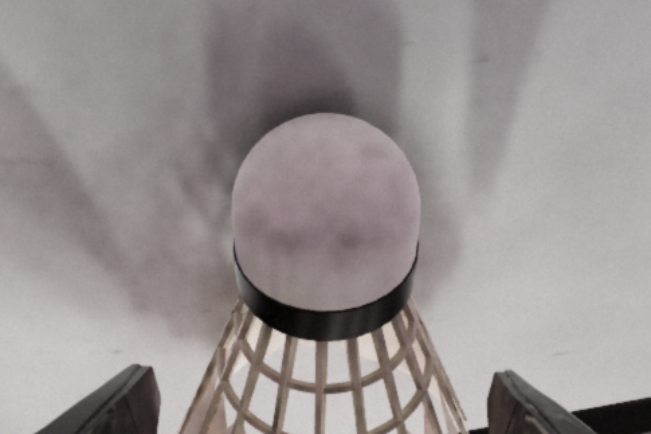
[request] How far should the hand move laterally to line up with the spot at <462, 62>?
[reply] right: 0.8 inches
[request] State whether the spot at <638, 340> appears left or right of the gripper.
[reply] right
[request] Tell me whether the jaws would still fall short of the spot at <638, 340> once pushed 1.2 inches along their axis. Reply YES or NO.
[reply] YES
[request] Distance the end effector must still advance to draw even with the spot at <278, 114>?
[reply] 0.3 inches
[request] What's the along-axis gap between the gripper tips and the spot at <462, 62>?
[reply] 0.4 inches
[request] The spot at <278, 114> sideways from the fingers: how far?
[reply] left: 0.2 inches
